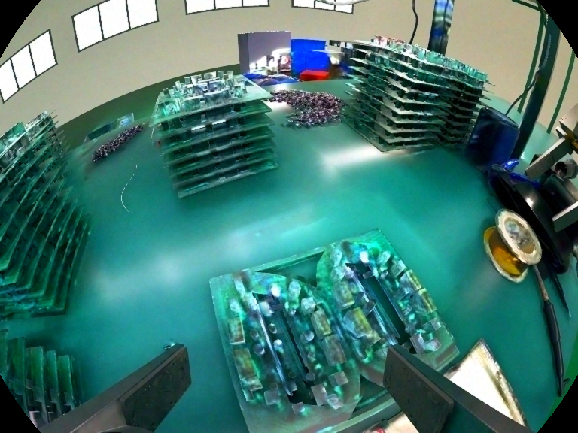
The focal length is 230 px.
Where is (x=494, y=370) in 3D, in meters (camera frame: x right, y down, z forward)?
(0.204, 0.153, 0.120)

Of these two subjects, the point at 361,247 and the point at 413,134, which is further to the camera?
the point at 413,134

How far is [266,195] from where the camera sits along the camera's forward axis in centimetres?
29.6

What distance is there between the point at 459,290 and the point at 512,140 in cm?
35.9

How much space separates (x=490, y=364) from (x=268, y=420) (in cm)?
21.4

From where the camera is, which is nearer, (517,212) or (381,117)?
(517,212)

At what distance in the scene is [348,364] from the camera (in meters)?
0.138

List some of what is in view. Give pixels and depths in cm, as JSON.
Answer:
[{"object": "circuit board", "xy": [319, 331], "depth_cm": 14.4}, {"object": "tall board stacks", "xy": [38, 213], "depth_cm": 16.2}, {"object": "large board stacks", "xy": [412, 95], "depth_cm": 30.7}]

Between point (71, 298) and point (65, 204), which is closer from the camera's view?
point (71, 298)

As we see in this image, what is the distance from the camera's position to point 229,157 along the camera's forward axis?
0.944ft

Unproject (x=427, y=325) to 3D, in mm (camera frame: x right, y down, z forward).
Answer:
(111, 88, 144)

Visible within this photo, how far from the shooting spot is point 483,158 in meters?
0.337

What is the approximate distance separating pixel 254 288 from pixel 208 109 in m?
0.198

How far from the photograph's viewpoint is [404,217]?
0.268 m

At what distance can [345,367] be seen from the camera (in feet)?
0.449

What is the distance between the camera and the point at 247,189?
30.5 cm

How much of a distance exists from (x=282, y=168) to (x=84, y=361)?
0.366 m

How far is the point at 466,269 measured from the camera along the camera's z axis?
20.9 centimetres
